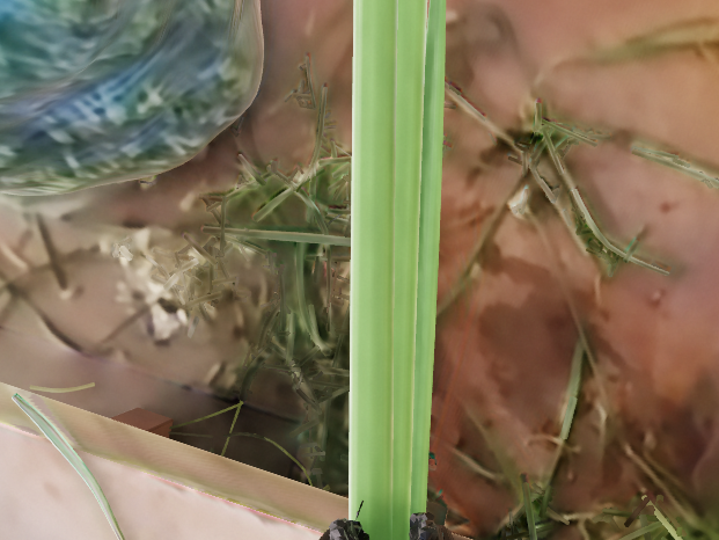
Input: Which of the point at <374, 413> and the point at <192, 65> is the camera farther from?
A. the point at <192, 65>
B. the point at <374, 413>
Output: A.
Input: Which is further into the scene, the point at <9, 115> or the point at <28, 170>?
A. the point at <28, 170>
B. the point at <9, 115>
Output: A.
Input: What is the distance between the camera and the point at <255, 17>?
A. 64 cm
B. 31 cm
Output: A.
